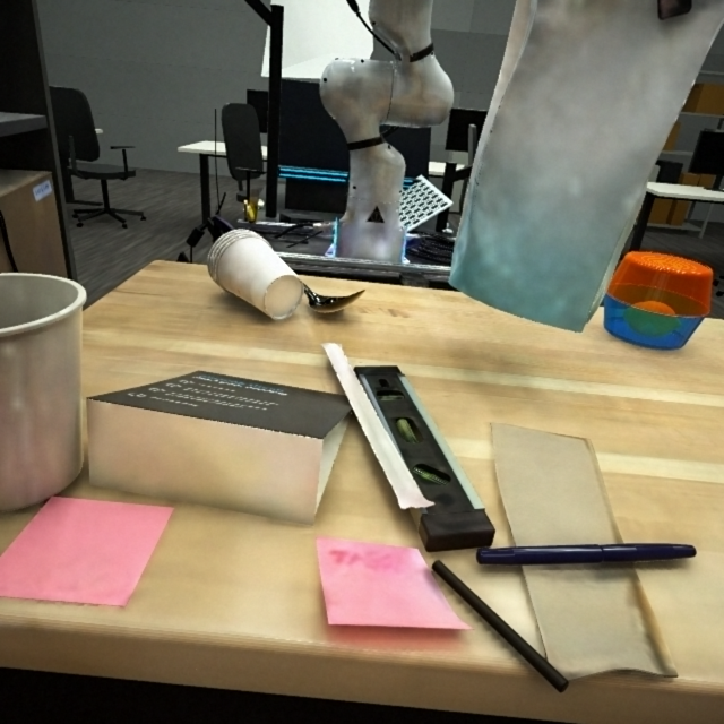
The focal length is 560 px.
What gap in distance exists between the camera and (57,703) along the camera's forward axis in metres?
0.310

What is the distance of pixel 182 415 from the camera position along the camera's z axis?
1.093 ft

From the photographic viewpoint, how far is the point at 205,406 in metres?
0.367

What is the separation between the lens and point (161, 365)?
513 mm

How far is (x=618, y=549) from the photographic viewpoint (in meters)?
0.334

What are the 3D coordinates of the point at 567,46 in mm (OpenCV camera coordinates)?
(168, -257, 454)

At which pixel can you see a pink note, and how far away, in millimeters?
(82, 562), 300 millimeters

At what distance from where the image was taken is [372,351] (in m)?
0.588

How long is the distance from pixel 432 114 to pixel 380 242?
258 mm

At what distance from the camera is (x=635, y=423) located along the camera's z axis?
0.502 meters

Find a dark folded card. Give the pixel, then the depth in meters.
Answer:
(235,419), 0.342 meters

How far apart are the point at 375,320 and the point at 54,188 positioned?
1.032 m

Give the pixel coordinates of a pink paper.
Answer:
[373,570]

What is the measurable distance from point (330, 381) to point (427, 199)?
3.527ft

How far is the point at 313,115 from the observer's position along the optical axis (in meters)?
1.583

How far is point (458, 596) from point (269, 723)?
5.03 inches

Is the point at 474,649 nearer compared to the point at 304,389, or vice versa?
the point at 474,649

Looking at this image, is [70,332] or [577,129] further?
[577,129]

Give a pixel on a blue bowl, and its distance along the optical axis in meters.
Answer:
(671,338), 0.657 meters

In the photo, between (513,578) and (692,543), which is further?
(692,543)

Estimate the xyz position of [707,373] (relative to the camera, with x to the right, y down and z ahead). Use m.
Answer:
(0.387, 0.013, 0.622)

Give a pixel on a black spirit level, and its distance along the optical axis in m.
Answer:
(419,436), 0.426 m
